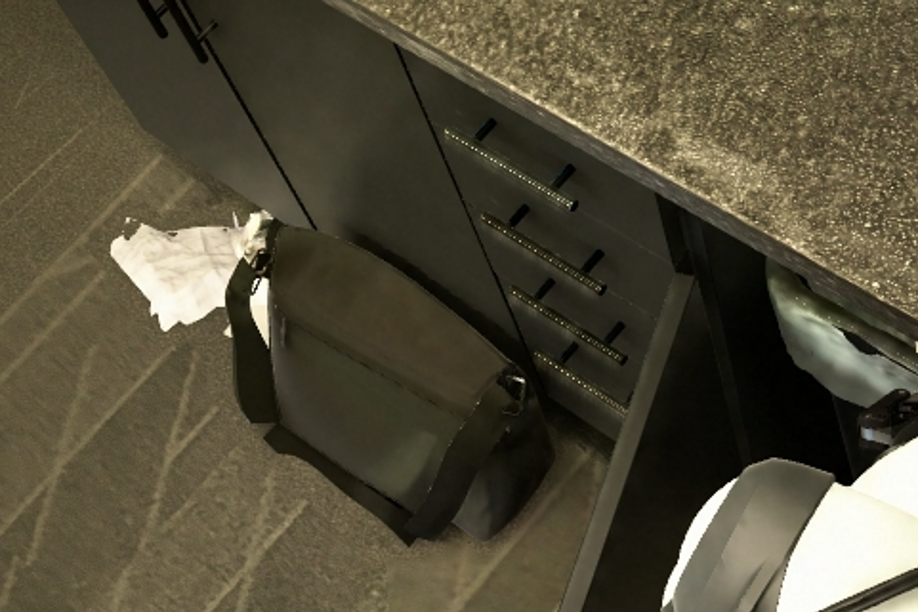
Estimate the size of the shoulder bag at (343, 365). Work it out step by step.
Physical size ≈ 47.2 cm
Endpoints: (229, 283), (529, 499)
Size in pixels = √((529 − 229)² + (499 − 283)²) = 370 px
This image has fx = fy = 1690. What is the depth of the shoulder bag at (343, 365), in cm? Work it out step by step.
Distance from the camera = focal length × physical size ÷ size in pixels = 1690 × 47.2 ÷ 370 = 215.6 cm
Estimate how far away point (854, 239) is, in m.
1.265
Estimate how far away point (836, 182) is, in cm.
129.2
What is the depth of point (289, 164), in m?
2.131
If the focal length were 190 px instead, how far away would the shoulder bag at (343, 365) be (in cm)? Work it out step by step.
Distance from the camera = focal length × physical size ÷ size in pixels = 190 × 47.2 ÷ 370 = 24.2 cm
